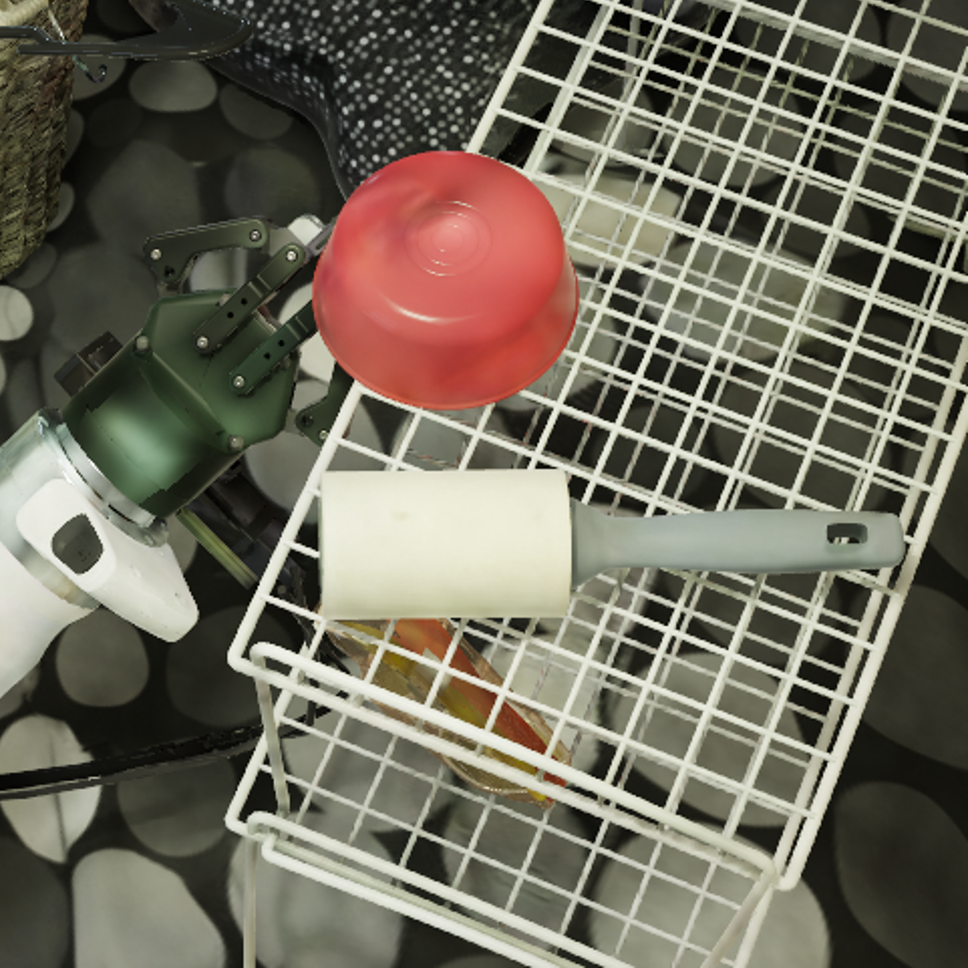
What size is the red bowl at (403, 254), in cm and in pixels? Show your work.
Physical span ≈ 11.6 cm
Edge pixels: (316, 324), (565, 241)
Span in pixels = sqrt((565 - 316)^2 + (324 - 241)^2) = 262 px
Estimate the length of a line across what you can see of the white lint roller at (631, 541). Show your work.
Physical span ≈ 24.1 cm
Edge pixels: (318, 545), (903, 539)
Span in pixels = sqrt((903 - 318)^2 + (545 - 539)^2) = 585 px
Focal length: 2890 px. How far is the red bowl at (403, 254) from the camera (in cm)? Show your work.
Distance = focal length * physical span / span in pixels = 2890 * 11.6 / 262 = 128.0 cm
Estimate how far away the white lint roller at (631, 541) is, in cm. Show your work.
Distance = focal length * physical span / span in pixels = 2890 * 24.1 / 585 = 119.1 cm
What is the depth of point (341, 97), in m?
1.659
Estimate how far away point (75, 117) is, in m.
1.746
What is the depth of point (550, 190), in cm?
172.1
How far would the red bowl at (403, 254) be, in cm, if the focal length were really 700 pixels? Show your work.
Distance = focal length * physical span / span in pixels = 700 * 11.6 / 262 = 31.0 cm
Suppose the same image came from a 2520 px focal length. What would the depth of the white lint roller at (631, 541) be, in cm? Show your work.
Distance = focal length * physical span / span in pixels = 2520 * 24.1 / 585 = 103.8 cm
